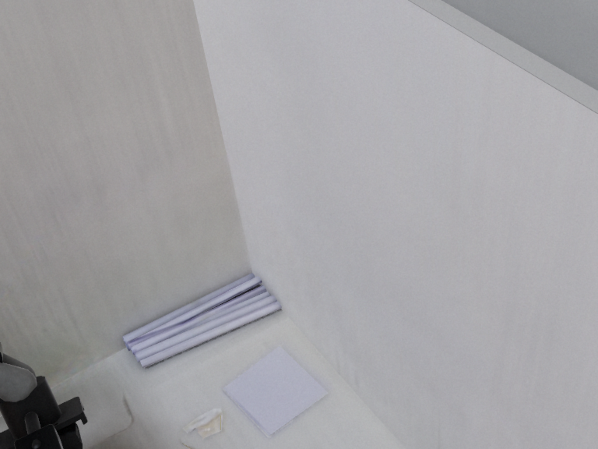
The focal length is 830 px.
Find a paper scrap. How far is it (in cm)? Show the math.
Position in the image: (189, 426)
Endpoints: (183, 430), (220, 408)
Apparent span = sqrt((220 - 183)^2 + (430 - 408)^2) = 43 px
Physical span: about 5.4 cm
Distance from the camera = focal length * physical span / apparent span = 830 * 5.4 / 43 = 104.2 cm
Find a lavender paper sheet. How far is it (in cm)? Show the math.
Position in the image: (269, 401)
Endpoints: (246, 413), (303, 369)
Apparent span = sqrt((303 - 246)^2 + (413 - 369)^2) = 72 px
Physical span: about 9.6 cm
Distance from the camera = focal length * physical span / apparent span = 830 * 9.6 / 72 = 110.7 cm
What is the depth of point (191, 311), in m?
1.17
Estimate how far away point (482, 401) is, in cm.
76.2
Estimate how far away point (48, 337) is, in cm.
107.0
